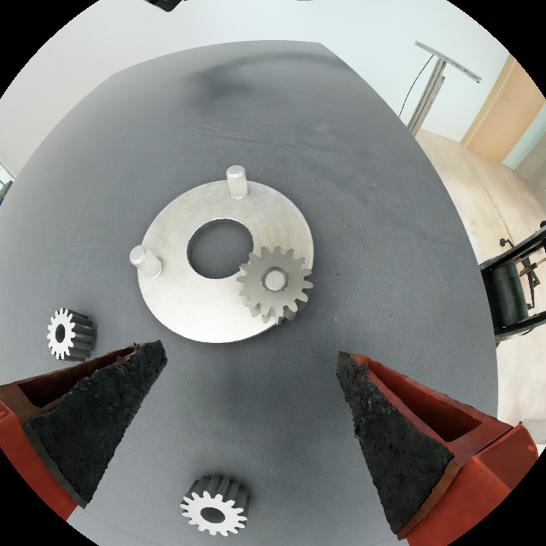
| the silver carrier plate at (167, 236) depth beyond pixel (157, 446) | 5 cm |
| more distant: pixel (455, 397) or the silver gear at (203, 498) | pixel (455, 397) |
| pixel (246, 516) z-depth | 7 cm |
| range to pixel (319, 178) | 20 cm |
